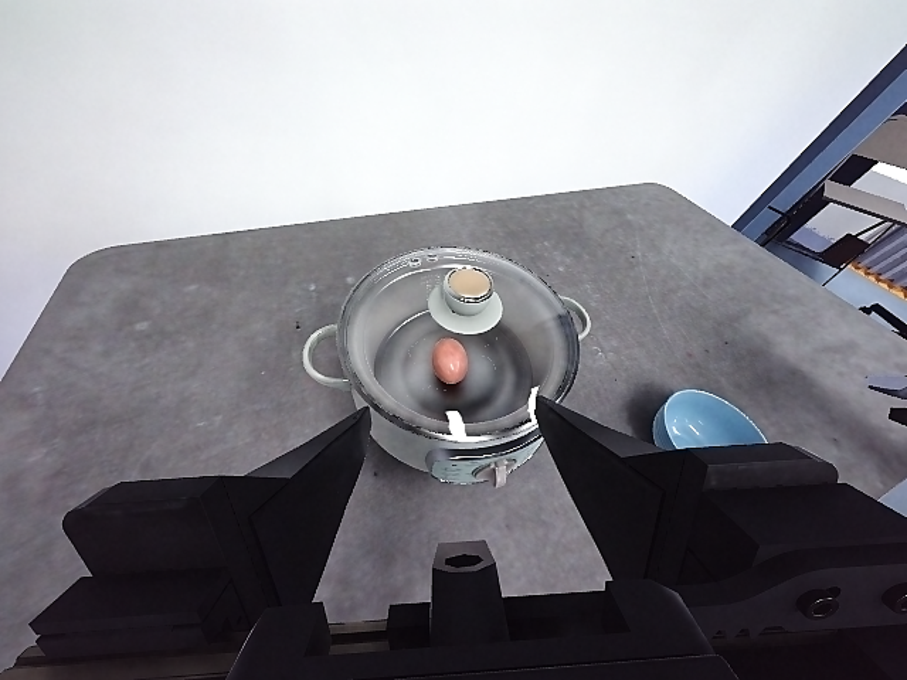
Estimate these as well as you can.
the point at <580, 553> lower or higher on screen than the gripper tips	lower
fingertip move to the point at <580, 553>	right: 14 cm / down: 23 cm / forward: 9 cm
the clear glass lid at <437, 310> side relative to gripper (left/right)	left
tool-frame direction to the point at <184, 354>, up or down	down
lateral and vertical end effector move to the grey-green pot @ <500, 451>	right: 4 cm / down: 8 cm
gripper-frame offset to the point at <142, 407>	left: 37 cm / down: 11 cm / forward: 20 cm
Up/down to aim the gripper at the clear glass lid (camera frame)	up
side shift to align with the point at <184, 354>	left: 36 cm
